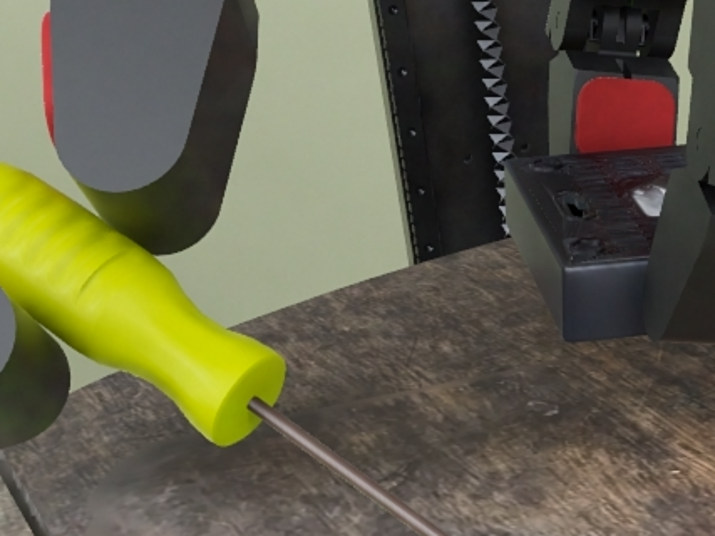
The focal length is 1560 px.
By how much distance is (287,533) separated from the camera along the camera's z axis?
1.548 feet

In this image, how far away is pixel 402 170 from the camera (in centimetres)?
101.4

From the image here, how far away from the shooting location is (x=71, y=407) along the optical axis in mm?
578

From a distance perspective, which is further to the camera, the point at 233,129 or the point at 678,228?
the point at 678,228

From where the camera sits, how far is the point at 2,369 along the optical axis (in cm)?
28.1

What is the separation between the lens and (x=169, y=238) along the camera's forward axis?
31.7 centimetres

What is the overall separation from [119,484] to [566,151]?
0.19 m

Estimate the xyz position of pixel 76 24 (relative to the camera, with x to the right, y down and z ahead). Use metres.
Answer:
(-0.054, -0.047, 0.301)

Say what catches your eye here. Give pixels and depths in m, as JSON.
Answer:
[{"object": "green screwdriver", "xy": [24, 211], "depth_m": 0.314}]

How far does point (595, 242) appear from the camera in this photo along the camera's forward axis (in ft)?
1.48

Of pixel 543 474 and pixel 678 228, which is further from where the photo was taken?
pixel 543 474

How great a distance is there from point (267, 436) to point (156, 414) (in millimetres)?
50

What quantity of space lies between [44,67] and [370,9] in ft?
2.33

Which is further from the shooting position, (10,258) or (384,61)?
(384,61)

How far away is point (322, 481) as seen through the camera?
498 millimetres

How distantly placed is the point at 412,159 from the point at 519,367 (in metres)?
0.46

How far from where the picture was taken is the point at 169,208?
0.30m

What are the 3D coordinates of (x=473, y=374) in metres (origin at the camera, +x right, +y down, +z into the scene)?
(0.041, 0.037, 0.552)
